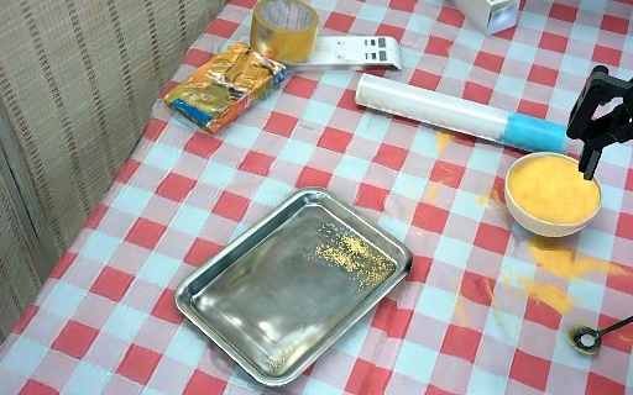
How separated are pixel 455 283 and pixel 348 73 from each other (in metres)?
0.384

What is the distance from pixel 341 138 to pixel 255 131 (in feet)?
0.390

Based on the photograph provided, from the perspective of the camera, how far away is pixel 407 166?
3.568 feet

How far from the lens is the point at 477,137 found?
1.121 meters

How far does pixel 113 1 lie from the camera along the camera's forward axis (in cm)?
118.5

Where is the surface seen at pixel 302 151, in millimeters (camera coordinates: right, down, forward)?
(-19, -62, 1098)

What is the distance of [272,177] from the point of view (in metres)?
1.067

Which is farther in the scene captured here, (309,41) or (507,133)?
(309,41)

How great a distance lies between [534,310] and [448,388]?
0.147 metres

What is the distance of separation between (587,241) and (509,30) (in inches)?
16.00

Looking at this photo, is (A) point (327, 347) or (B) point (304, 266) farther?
(B) point (304, 266)

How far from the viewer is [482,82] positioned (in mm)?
1188

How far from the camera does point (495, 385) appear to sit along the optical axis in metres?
0.883

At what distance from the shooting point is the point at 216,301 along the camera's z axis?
3.096 ft

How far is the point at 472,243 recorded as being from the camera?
1006mm

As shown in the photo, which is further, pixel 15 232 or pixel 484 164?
pixel 15 232

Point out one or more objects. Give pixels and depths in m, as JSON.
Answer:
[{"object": "white blue roll", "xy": [444, 116], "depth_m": 1.101}, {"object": "metal tray", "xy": [299, 240], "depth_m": 1.002}, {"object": "spoon", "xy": [576, 341], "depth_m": 0.918}, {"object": "white elongated block", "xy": [369, 59], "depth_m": 1.192}]

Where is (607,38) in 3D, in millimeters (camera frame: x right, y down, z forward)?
(447, -244, 1259)
